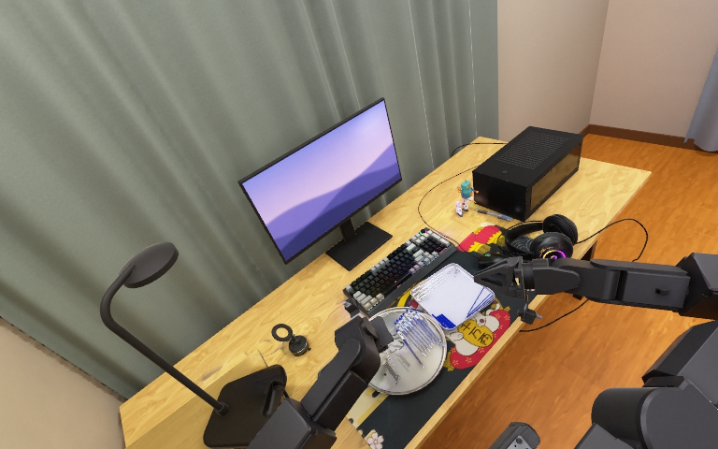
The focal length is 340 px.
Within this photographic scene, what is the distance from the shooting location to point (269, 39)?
0.959m

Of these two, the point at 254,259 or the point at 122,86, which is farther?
the point at 254,259

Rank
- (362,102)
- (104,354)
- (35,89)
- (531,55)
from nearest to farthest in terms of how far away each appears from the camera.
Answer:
(35,89), (104,354), (362,102), (531,55)

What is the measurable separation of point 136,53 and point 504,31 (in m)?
1.593

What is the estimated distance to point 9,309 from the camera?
84.4cm

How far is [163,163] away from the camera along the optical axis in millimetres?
907

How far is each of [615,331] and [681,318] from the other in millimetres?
277

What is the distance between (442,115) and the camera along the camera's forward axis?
1.521 meters

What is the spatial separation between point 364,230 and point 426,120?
0.586 meters

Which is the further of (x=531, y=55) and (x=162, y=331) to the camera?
(x=531, y=55)

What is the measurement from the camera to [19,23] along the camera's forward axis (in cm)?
67.9

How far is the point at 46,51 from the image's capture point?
720mm

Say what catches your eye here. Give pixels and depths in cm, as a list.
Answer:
- computer case (512, 168): 116.7 cm
- white rectangular tray (461, 295): 100.8 cm
- desk lamp (238, 402): 78.3 cm
- monitor (297, 191): 104.8 cm
- keyboard (411, 258): 113.3 cm
- round metal tray (398, 381): 86.4 cm

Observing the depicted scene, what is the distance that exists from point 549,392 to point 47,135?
1872mm

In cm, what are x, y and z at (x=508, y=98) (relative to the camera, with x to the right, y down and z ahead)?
(82.4, -69.5, 188.8)

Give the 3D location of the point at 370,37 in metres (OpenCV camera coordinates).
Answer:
(0.040, -0.633, 1.159)

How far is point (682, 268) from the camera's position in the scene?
64.0cm

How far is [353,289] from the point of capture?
3.637 ft
